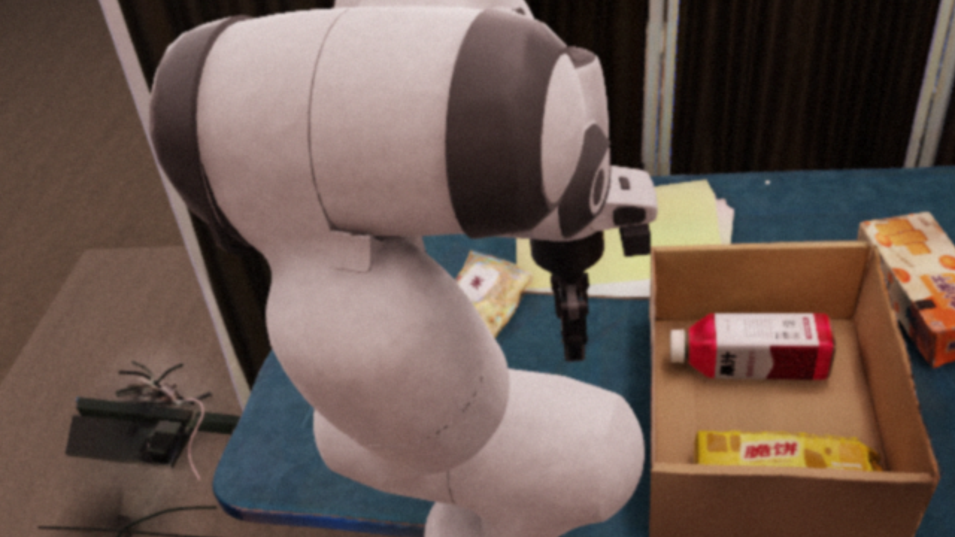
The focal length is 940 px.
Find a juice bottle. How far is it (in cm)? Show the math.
Position in the image: (778, 354)
Edge pixels: (759, 313), (759, 378)
Size in the image = 378 - 313 = 65 px
Actual size ≈ 8.0 cm
Distance = focal length · actual size / size in the image = 940 · 8.0 / 65 = 115.7 cm
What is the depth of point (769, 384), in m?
1.149
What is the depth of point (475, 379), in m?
0.524
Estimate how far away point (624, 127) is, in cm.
163.0
